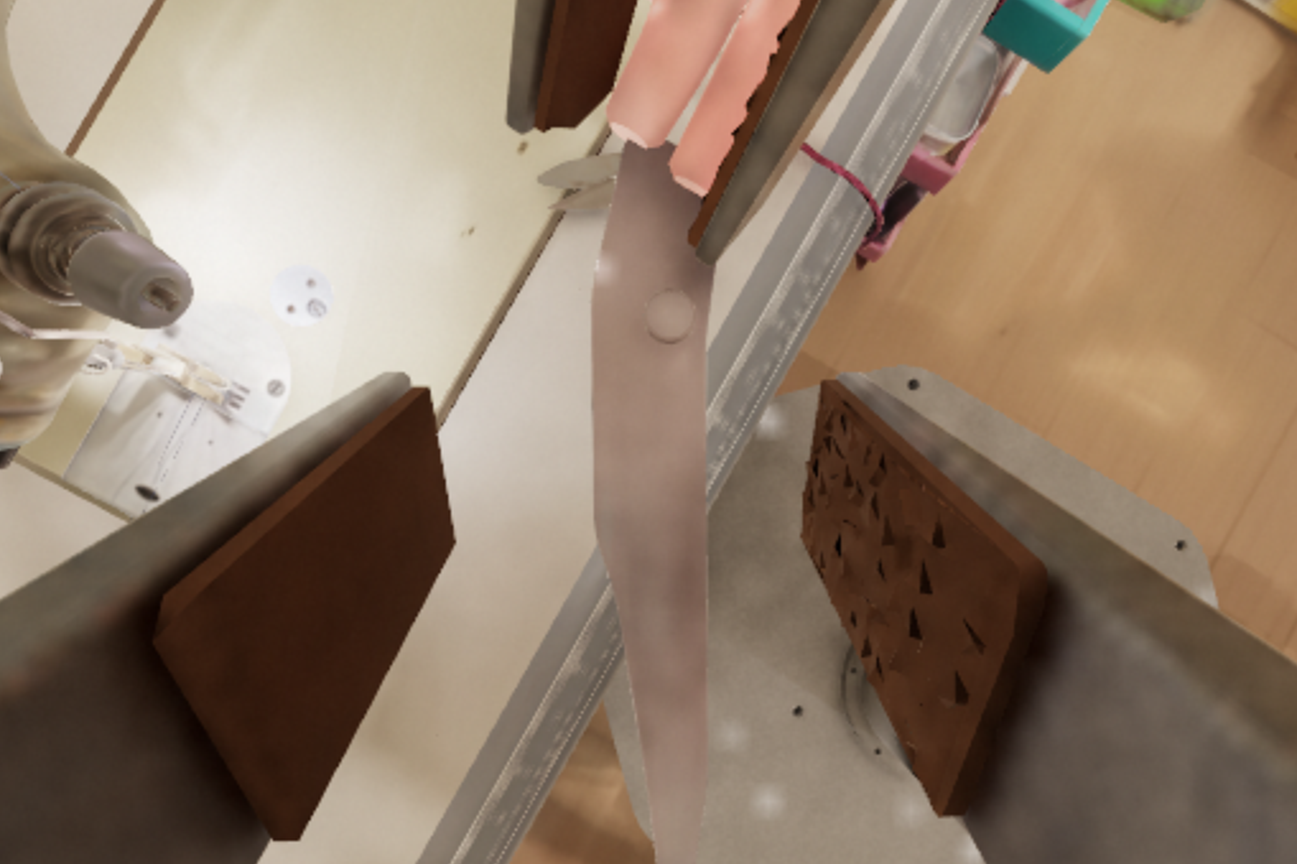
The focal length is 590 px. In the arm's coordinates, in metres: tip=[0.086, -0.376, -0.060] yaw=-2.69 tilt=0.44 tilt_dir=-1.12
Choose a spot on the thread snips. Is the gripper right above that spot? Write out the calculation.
Thread snips: pixel (574, 174)
Where the gripper would land: (631, 468)
Offset right in the image: about -0.024 m
Offset up in the image: about 0.127 m
Image right, in the arm's axes = (cos(yaw), sin(yaw)) = (cos(-2.69), sin(-2.69)) = (-0.900, -0.436)
Image up, in the arm's axes = (-sin(yaw), cos(yaw)) = (0.436, -0.900)
Move = offset right * image right + offset up * image up = -0.024 * (-0.900, -0.436) + 0.127 * (0.436, -0.900) = (0.077, -0.104) m
New position = tip + move = (0.086, -0.376) + (0.077, -0.104) = (0.163, -0.480) m
Length of the move = sqrt(0.077^2 + (-0.104)^2) = 0.129 m
Lined up (within 0.02 m)? 0.129 >= 0.02, so no
